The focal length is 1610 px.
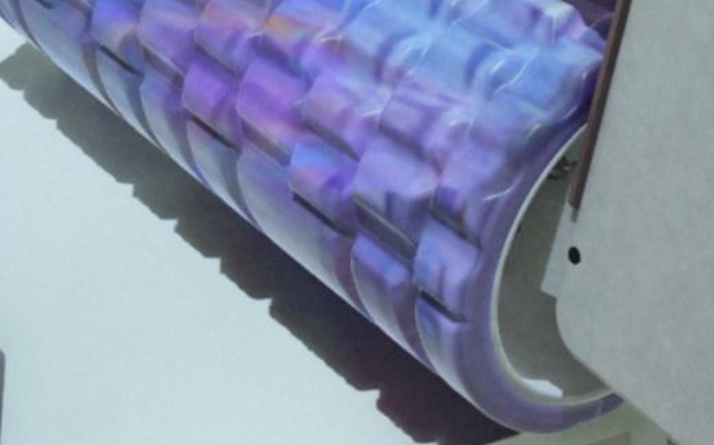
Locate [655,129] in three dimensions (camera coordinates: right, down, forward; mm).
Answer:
(77, -24, 415)

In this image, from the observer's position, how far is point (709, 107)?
0.398m

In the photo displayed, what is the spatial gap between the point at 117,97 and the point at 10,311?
0.291 ft

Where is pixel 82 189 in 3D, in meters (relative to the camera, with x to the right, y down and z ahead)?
(-0.111, -0.013, 0.653)

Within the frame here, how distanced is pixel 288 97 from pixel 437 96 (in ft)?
0.192

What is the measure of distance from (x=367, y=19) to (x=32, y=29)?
20.4 centimetres

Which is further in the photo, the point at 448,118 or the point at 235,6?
the point at 235,6

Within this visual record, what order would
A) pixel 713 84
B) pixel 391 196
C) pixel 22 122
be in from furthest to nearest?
pixel 22 122, pixel 391 196, pixel 713 84

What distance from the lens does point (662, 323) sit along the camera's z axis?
0.424 meters

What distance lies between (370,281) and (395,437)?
69 millimetres

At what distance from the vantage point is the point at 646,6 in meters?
0.411

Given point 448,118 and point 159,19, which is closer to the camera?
point 448,118

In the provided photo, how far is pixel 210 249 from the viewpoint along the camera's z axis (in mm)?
611

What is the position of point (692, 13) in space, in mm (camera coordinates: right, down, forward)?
(83, -52, 398)

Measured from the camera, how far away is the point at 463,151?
448mm

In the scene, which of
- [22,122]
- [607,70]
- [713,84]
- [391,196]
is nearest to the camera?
[713,84]

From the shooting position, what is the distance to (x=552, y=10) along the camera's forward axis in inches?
17.99

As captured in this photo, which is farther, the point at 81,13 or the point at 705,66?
the point at 81,13

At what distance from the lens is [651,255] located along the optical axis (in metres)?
0.423

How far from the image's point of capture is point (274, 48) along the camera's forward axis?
1.655ft

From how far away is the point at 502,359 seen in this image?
1.525 ft

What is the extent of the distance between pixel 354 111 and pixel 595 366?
0.334 ft

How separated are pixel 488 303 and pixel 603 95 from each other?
66 mm
